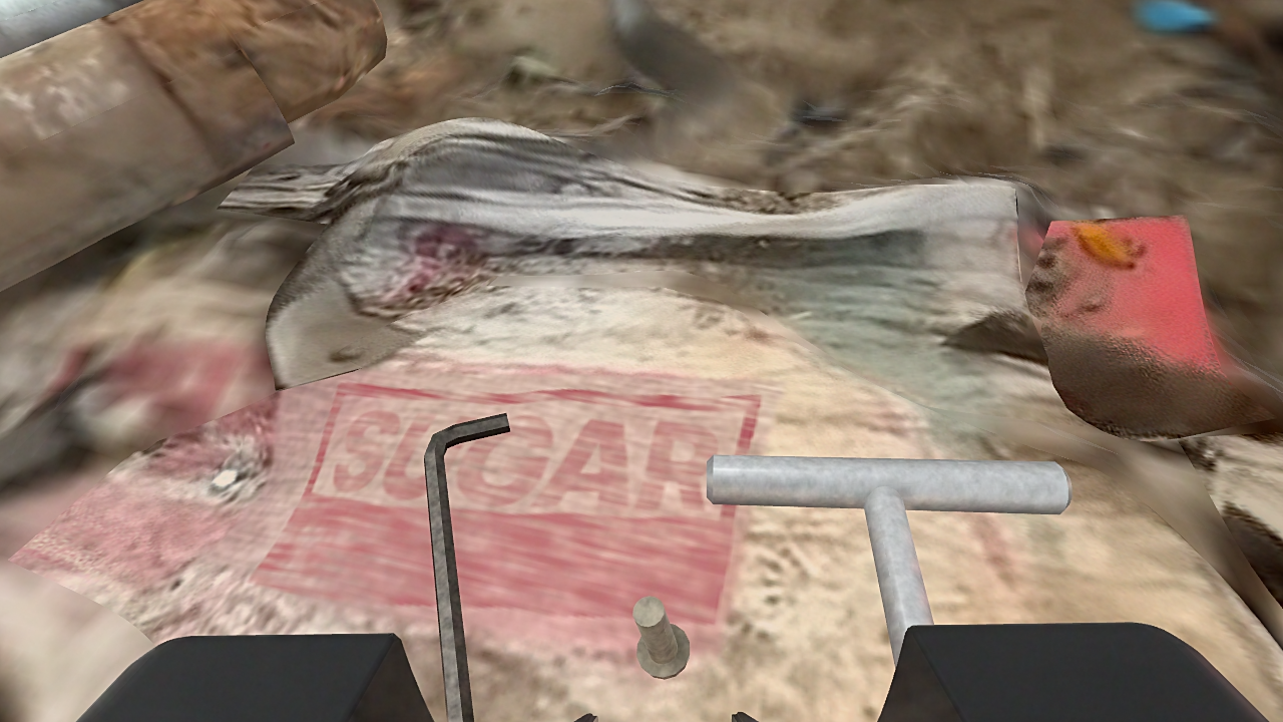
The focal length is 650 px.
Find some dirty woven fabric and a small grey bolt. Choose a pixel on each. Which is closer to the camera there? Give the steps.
Dirty woven fabric: pixel (494, 192), depth ≈ 32.5 cm
Small grey bolt: pixel (668, 643), depth ≈ 15.7 cm
Comparison: 15.7 < 32.5
Closer: small grey bolt
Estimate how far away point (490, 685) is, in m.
0.164
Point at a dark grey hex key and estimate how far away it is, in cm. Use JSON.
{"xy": [437, 490], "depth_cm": 19.4}
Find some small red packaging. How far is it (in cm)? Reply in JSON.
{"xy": [1085, 278], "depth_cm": 29.5}
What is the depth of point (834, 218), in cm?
31.9
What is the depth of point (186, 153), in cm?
31.0
